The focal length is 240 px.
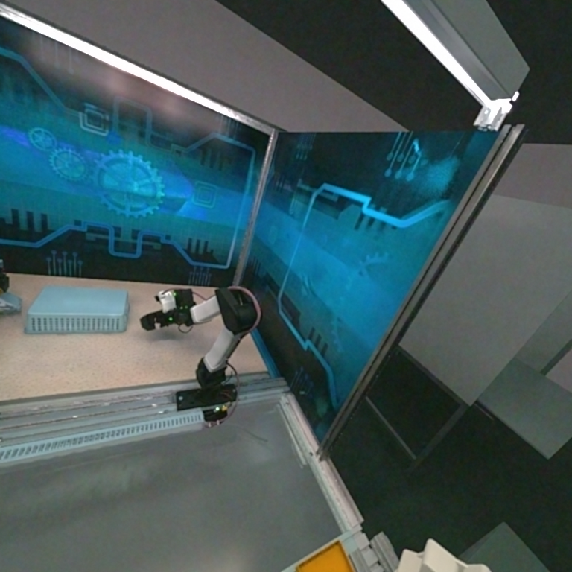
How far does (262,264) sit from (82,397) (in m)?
0.870

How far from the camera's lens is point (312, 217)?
3.075ft

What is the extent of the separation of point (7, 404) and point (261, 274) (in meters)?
0.968

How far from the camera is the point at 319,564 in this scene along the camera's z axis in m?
0.517

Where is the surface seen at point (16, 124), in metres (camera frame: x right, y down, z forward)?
(-0.973, -0.583, 0.882)

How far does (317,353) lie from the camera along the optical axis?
2.794 ft

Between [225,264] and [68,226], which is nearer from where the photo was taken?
[68,226]

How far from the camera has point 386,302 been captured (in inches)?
24.76

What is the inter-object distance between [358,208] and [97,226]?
1159mm

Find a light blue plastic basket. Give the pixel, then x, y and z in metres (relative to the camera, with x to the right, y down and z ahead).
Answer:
(107, 299), at (-0.723, 0.056, 0.990)

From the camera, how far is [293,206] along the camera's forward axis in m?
1.067

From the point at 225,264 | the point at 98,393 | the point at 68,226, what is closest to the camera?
the point at 98,393

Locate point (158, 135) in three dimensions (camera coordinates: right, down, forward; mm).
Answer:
(-557, -658, 1065)

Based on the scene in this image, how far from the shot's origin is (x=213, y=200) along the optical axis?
1288mm

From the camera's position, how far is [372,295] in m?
0.671

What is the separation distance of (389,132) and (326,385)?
0.768m

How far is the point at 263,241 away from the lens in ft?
4.291

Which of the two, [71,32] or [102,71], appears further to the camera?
[102,71]
